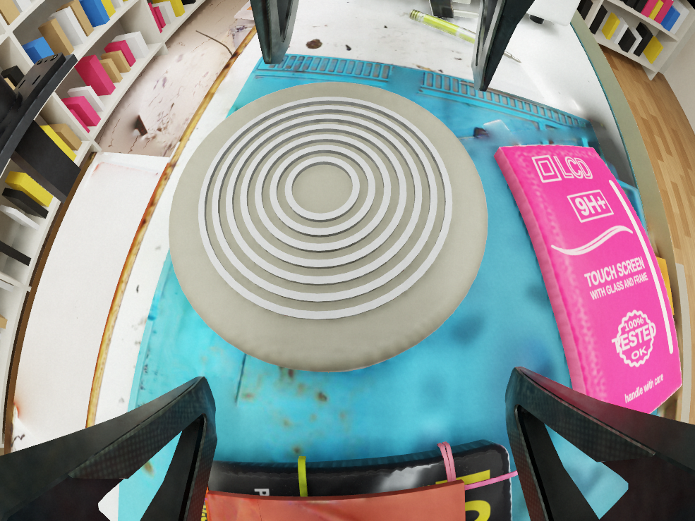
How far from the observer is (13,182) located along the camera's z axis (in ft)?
2.717

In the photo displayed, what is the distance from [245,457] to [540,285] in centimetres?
17.3

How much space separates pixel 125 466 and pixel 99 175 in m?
0.308

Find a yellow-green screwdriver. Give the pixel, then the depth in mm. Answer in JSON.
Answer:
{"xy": [466, 32], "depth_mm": 224}

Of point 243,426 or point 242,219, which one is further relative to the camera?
point 243,426

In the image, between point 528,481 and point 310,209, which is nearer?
point 528,481

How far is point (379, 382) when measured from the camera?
5.72 inches

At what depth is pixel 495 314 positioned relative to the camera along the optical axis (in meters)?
0.154

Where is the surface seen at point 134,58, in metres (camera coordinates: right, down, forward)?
(-1.142, -1.038, 1.272)

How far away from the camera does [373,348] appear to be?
9.8cm

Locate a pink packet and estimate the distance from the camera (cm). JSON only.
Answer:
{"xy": [590, 285], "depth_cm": 14.1}

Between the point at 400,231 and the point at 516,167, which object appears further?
the point at 516,167

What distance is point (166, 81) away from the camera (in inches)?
52.51

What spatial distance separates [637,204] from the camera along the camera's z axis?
0.175m

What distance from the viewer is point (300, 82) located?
21.0cm

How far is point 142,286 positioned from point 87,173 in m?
0.200

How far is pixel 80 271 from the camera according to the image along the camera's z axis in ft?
0.727

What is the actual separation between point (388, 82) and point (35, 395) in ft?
1.279

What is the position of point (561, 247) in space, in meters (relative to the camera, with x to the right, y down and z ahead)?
(0.113, -0.005, 0.150)
